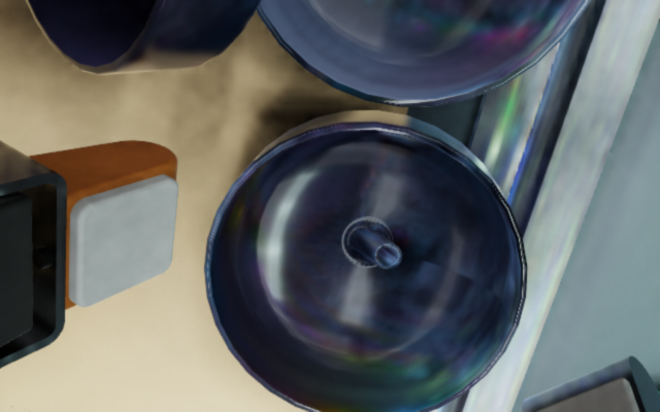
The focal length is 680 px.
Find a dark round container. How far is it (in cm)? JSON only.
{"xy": [433, 274], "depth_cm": 18.5}
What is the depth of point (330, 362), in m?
0.187
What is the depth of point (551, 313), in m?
0.209
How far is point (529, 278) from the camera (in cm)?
19.7
